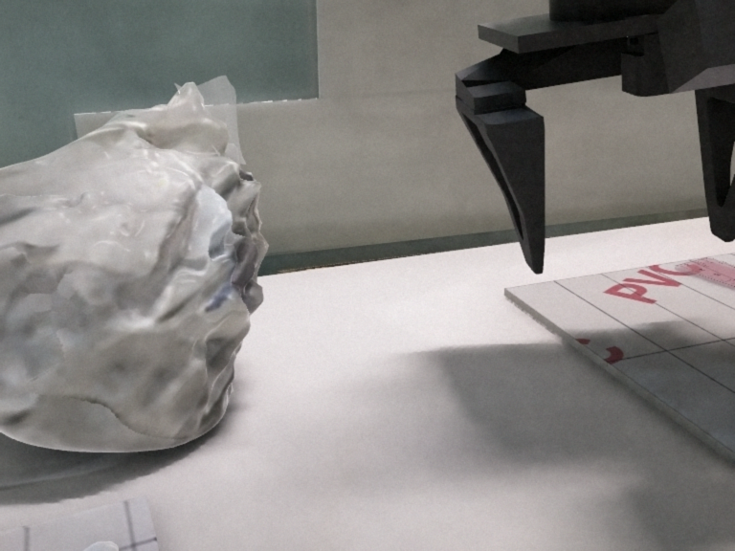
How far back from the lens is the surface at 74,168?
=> 28.1 centimetres
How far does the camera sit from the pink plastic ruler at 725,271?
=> 42.0 centimetres
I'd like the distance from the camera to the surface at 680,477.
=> 25.4 centimetres
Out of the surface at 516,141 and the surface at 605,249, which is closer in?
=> the surface at 516,141
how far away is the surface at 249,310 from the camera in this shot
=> 29.8 centimetres
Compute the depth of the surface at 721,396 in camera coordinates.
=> 29.4 centimetres
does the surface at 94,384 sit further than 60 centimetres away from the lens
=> no
